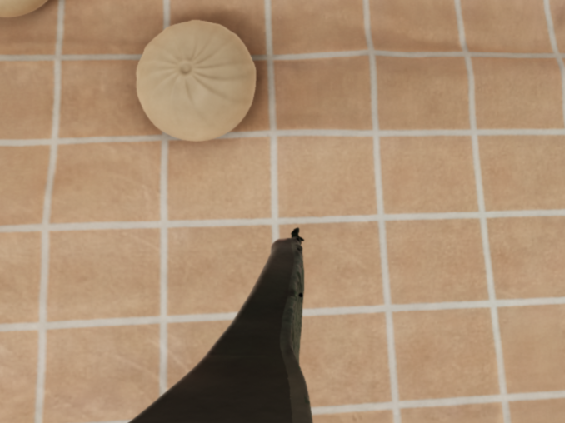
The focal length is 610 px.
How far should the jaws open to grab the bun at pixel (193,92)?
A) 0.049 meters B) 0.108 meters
A) 0.049 meters
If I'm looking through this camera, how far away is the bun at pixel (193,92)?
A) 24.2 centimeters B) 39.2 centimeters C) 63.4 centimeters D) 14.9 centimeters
A) 24.2 centimeters
